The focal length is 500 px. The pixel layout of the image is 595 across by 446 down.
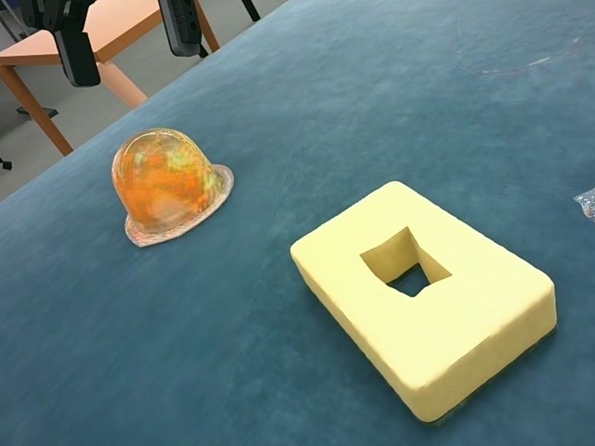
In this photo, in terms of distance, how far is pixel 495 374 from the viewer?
0.189m

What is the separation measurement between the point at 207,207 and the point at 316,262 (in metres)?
0.152

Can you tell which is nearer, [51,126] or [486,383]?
[486,383]

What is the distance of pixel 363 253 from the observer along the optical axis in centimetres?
23.2

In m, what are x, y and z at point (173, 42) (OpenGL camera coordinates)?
(-0.077, 0.112, -0.313)

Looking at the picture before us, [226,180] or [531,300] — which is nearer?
[531,300]

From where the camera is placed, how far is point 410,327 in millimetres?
190

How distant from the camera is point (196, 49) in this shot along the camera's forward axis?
328mm

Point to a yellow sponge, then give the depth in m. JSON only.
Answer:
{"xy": [422, 351], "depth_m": 0.180}

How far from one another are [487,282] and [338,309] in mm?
63

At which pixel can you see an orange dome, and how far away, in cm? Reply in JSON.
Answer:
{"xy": [149, 180], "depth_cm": 34.5}

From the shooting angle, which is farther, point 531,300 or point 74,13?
point 74,13

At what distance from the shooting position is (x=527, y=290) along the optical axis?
7.17 inches

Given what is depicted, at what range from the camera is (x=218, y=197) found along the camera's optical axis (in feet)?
1.227

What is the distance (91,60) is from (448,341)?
322 millimetres

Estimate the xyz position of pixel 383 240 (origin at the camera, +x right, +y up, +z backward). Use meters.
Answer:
(0.041, -0.008, -0.233)

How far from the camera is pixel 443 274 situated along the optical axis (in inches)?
8.30

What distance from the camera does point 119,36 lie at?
1.190m
